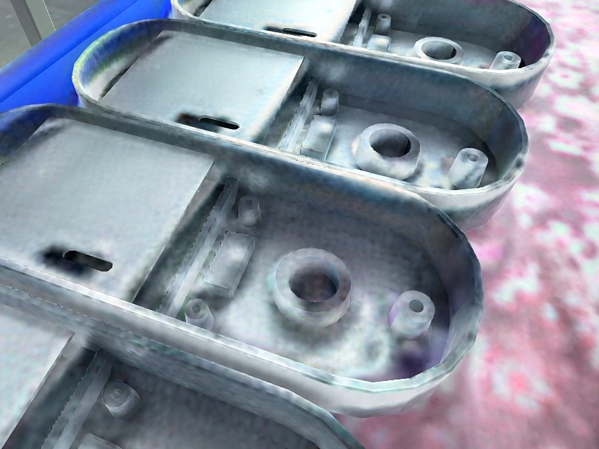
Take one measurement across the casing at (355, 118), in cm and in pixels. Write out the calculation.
Actual size ≈ 17.6 cm
Opposite edges: (101, 35), (521, 173)
Size in the image = √((521 - 101)² + (173 - 35)²) = 442 px
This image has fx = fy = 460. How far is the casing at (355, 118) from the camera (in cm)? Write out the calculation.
Distance from the camera = focal length · actual size / size in the image = 460 · 17.6 / 442 = 18.3 cm
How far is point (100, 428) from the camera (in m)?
0.119
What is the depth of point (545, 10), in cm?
25.2
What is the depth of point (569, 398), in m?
0.124
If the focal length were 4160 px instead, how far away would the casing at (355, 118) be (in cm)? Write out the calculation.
Distance from the camera = focal length · actual size / size in the image = 4160 · 17.6 / 442 = 165.6 cm
